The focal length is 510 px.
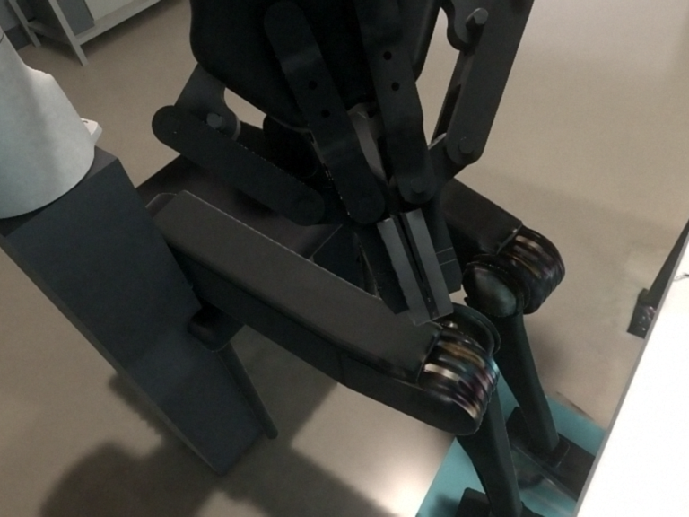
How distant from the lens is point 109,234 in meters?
0.587

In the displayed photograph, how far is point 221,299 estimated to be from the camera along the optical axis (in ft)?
2.365

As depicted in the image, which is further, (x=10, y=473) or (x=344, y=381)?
(x=10, y=473)

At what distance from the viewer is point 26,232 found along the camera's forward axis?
0.505 meters

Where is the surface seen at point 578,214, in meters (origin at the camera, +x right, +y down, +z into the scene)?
(0.636, -0.119, 1.410)

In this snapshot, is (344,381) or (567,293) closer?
(344,381)

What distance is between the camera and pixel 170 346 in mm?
752

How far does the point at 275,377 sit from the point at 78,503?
0.482 meters

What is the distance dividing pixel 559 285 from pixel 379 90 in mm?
1236

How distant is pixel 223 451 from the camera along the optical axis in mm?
1009

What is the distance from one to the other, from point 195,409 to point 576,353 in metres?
0.823

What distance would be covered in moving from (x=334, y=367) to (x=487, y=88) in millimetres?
530

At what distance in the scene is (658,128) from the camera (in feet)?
5.254

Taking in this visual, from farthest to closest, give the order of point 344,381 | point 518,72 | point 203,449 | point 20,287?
point 518,72 → point 20,287 → point 203,449 → point 344,381

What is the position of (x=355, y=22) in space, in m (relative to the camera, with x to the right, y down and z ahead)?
(0.003, -0.070, 0.150)

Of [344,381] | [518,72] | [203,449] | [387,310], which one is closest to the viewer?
[387,310]

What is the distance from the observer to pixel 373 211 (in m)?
0.161

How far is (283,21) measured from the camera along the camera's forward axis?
5.65 inches

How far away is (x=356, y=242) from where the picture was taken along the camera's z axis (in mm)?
1103

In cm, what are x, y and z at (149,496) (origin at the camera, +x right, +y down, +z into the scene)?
(-40.5, 49.4, 103.9)

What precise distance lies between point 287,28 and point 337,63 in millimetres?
19

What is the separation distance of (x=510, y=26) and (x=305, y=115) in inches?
2.67

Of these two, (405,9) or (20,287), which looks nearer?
(405,9)
